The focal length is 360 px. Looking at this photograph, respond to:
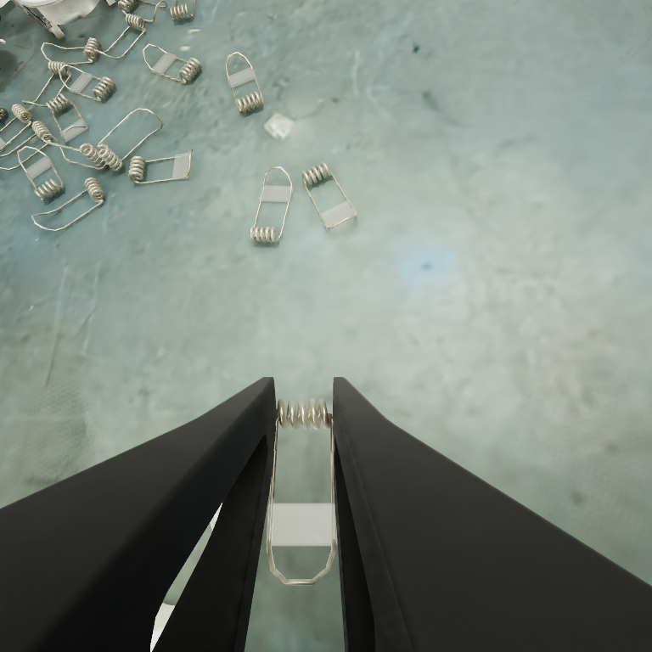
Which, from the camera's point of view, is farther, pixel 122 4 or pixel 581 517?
pixel 122 4

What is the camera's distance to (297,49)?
215 millimetres

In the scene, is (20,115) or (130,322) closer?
(130,322)

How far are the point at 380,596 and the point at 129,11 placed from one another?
0.361 m

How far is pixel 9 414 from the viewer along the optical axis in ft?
0.564

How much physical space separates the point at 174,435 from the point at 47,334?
0.180 metres

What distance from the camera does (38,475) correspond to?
0.525ft

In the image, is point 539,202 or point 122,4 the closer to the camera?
point 539,202

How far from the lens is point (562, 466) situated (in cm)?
12.8

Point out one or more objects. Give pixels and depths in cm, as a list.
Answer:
- loose spring clip [281,524]: 8.4 cm

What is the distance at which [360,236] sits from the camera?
0.170m

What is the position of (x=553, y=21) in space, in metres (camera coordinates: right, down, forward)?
(0.120, -0.161, 0.189)

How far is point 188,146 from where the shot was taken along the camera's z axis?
0.206 metres

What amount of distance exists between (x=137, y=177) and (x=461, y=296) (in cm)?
18.6

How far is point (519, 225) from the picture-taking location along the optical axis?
158mm

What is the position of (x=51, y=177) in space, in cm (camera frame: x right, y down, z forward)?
(-16.7, -9.1, 21.7)

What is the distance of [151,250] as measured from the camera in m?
0.188

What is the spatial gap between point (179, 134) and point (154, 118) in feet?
0.081
